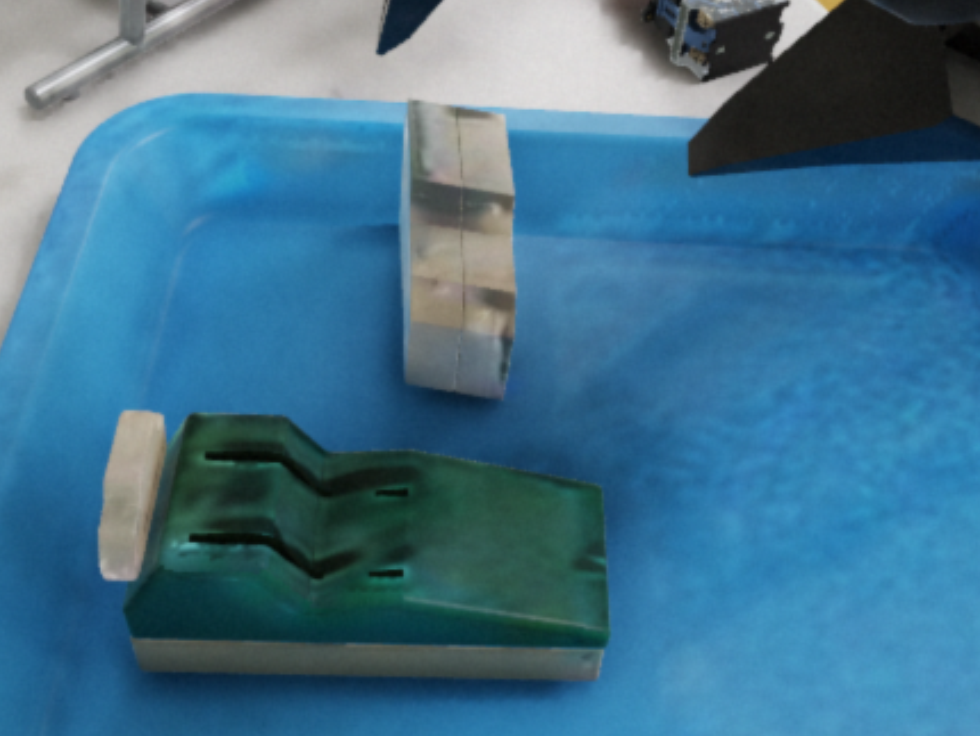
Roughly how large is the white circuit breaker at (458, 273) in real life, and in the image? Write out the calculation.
Actual size ≈ 8.1 cm
Endpoints: (454, 107), (461, 393)
Size in pixels = √((461 - 454)² + (393 - 107)²) = 286 px
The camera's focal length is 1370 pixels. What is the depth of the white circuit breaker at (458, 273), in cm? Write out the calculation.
Distance = focal length × actual size / size in pixels = 1370 × 8.1 / 286 = 38.8 cm
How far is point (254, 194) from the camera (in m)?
0.434
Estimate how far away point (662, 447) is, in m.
0.378
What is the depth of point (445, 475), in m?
0.328
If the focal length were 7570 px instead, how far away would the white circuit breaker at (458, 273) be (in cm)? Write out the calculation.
Distance = focal length × actual size / size in pixels = 7570 × 8.1 / 286 = 214.4 cm
